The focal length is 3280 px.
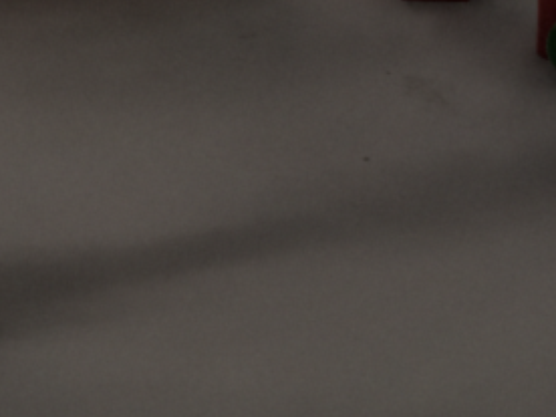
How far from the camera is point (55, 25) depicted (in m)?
2.334

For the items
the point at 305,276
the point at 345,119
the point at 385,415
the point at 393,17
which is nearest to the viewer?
the point at 385,415

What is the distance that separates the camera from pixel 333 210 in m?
2.089

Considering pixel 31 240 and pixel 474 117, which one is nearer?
pixel 31 240

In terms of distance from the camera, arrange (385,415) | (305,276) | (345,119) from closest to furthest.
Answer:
(385,415) < (305,276) < (345,119)

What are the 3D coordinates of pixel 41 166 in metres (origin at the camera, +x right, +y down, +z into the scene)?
(-0.154, -0.028, 2.141)

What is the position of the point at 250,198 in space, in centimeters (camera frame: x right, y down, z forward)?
(-1.7, -0.6, 210.3)

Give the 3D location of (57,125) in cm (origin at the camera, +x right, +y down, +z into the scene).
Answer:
(-14.7, -5.5, 219.3)

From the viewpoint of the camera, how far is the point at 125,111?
7.258 feet

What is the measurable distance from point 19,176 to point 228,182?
136 mm

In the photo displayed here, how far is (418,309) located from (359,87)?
30.6 cm

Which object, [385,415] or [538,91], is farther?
[538,91]

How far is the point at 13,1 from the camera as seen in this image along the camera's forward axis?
2370mm

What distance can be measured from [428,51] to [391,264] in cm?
31.0

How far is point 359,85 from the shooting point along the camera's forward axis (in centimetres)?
225.0

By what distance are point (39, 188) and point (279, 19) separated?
0.303 m

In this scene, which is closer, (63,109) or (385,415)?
(385,415)

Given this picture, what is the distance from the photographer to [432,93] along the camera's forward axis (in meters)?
2.239

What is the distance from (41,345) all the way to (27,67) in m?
0.380

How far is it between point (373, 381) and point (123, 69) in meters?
0.447

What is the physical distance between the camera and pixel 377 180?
212.6cm

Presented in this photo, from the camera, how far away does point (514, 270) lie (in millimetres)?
2020

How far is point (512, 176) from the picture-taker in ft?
6.994
